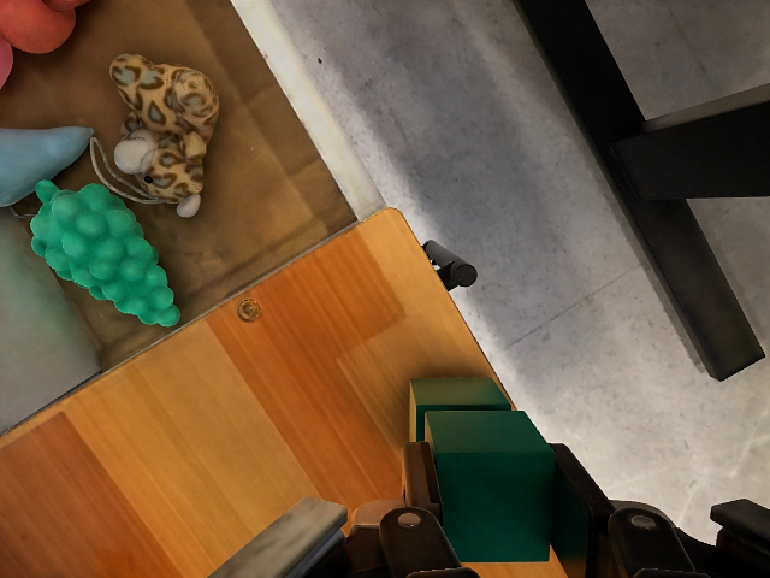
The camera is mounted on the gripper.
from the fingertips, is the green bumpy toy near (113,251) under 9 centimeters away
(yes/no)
no
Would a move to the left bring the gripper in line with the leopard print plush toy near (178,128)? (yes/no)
yes
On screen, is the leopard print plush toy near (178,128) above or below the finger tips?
above
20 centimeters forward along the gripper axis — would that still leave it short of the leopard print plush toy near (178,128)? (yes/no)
no
